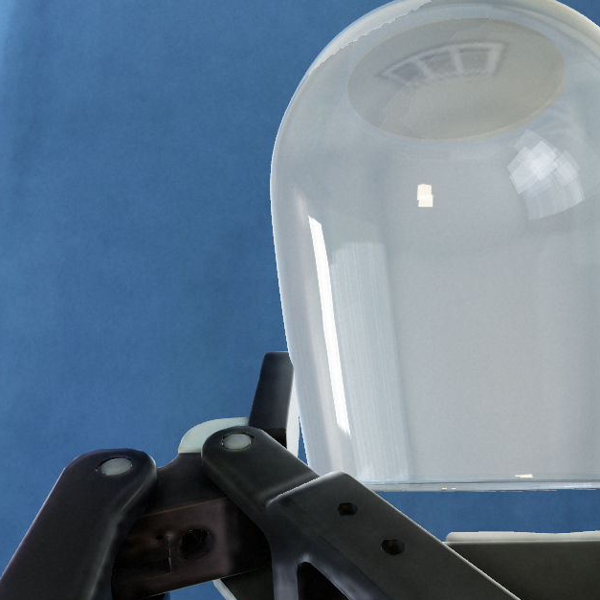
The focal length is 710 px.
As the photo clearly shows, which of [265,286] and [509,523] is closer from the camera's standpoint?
[509,523]

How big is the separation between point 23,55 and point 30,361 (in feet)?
0.372

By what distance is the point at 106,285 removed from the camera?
23.8 cm

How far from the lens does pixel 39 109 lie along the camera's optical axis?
0.839ft

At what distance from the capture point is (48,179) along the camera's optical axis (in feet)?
0.817

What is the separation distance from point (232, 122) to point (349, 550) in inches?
7.51

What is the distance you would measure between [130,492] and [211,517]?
1.5cm

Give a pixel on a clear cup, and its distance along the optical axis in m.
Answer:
(443, 301), 0.120 m

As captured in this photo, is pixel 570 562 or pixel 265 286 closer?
pixel 570 562

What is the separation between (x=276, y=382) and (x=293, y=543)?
5.2 centimetres

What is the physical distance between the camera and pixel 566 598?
84 millimetres

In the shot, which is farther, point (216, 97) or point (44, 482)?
point (216, 97)

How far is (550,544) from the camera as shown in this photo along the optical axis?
9.3 centimetres

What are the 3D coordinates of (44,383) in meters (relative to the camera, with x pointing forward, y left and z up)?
(0.233, 0.082, -0.027)

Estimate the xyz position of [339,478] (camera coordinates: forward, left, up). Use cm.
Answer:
(9.8, -0.5, -2.4)

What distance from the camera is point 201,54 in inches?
10.05

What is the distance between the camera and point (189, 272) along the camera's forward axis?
0.237 metres

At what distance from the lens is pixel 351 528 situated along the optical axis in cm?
8.8
